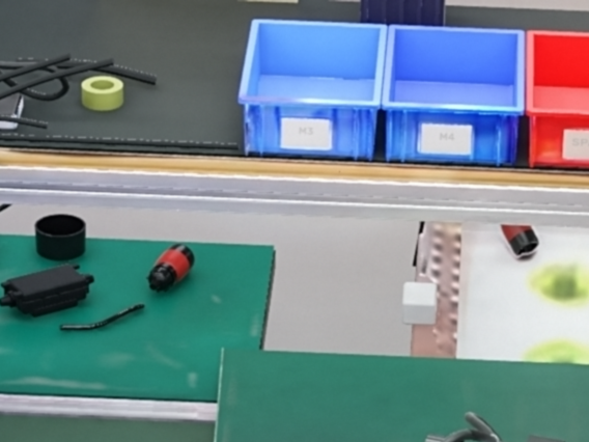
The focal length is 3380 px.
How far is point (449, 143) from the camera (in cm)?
321.7
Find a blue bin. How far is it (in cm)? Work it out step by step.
Pixel: (441, 99)
Opposite edges: (382, 92), (524, 98)
Size in the image = √((524 - 382)² + (98 - 92)²) = 142 px
Physical size ≈ 13.5 cm
Depth = focal length × physical size / size in the image = 3380 × 13.5 / 142 = 321.3 cm
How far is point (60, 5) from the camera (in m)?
3.516
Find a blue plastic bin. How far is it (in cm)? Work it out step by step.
Pixel: (333, 105)
Opposite edges: (240, 86), (381, 92)
Size in the image = √((381 - 240)² + (92 - 86)²) = 141 px
Physical size ≈ 13.4 cm
Depth = focal length × physical size / size in the image = 3380 × 13.4 / 141 = 321.2 cm
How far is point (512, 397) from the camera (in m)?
3.826
